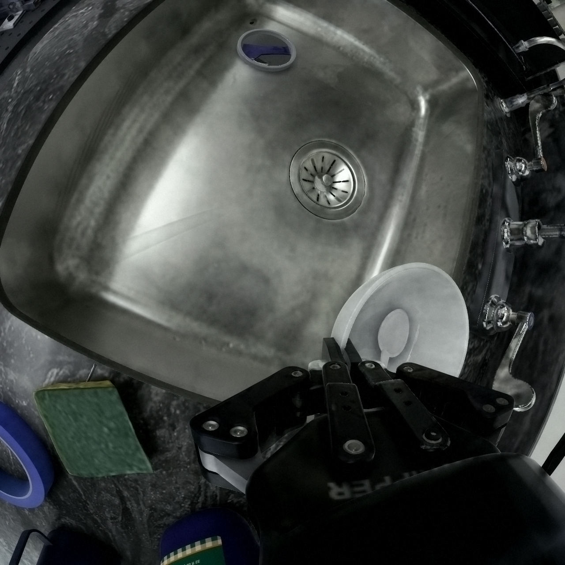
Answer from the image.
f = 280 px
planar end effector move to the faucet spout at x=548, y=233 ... 10 in to the right; 4 in up
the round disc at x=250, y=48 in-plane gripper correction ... 3 in to the left; 14 in up
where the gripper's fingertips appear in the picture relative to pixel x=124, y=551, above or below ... Above
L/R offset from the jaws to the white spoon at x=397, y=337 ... 2 in to the right
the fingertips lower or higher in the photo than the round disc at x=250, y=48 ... Lower
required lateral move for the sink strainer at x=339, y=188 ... Right
